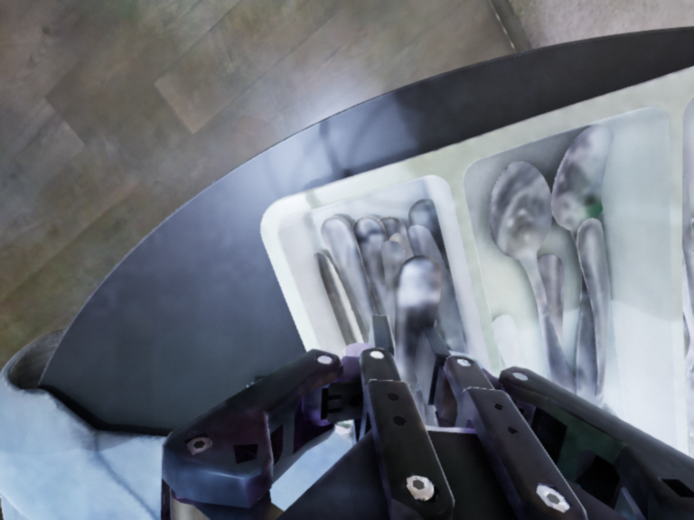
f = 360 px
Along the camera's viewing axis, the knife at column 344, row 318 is 23.1 cm out.
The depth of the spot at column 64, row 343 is 27.3 cm.
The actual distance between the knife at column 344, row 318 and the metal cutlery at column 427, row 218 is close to 8.2 cm.
